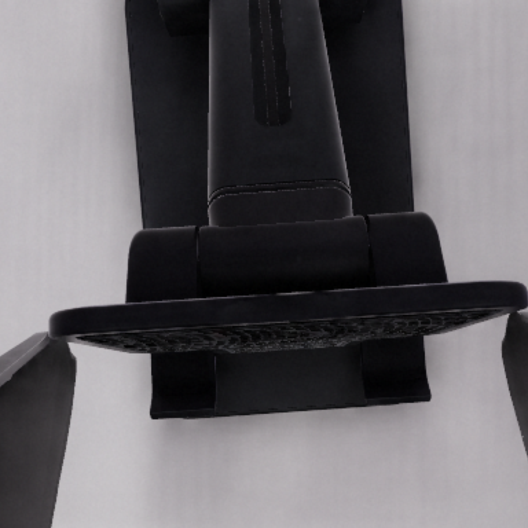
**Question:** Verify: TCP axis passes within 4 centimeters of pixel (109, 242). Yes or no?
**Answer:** No.

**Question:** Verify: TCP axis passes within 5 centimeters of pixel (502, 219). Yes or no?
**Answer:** No.

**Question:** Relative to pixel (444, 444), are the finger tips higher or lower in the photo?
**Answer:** Higher.

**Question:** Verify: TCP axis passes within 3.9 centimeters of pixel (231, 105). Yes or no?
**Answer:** Yes.

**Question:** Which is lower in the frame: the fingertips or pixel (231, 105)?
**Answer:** The fingertips.

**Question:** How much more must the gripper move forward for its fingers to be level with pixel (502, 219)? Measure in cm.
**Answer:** 5.5 centimeters.

